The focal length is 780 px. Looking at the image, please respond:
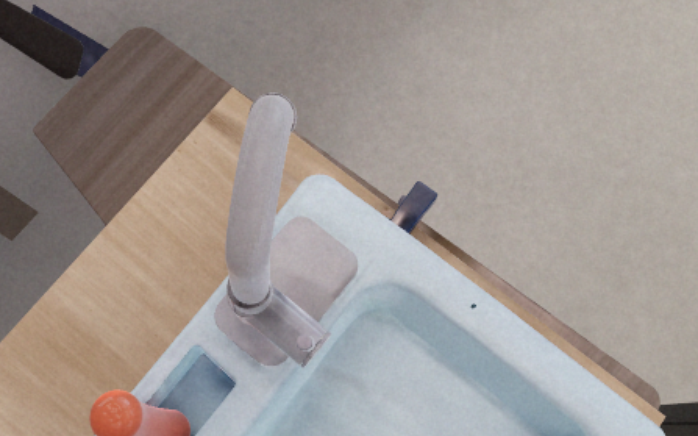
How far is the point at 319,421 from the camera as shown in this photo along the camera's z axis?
0.51 metres

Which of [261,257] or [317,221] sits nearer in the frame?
[261,257]

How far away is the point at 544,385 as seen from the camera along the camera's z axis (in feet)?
1.56

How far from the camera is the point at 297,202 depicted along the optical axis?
494 millimetres

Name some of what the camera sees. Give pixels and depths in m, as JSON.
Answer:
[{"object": "grey faucet spout", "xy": [255, 161], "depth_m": 0.328}, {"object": "blue clamp", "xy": [402, 218], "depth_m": 0.539}, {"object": "red sausage", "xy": [119, 408], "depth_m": 0.382}]

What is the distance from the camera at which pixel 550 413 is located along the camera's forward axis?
489mm

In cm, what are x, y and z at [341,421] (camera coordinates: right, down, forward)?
(-0.5, 13.3, 51.6)

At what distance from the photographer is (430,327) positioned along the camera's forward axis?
50.8cm

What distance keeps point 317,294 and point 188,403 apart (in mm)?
114

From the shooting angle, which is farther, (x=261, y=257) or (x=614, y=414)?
(x=614, y=414)

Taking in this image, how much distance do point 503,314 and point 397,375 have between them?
8.9 cm

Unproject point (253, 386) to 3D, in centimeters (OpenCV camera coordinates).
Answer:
(-5.7, 10.0, 46.3)

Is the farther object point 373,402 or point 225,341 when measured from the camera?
point 373,402

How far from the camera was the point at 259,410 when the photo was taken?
0.46m

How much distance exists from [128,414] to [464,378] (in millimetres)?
235

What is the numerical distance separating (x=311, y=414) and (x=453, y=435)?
0.307 feet

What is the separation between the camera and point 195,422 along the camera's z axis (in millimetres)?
491

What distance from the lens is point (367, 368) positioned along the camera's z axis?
528mm
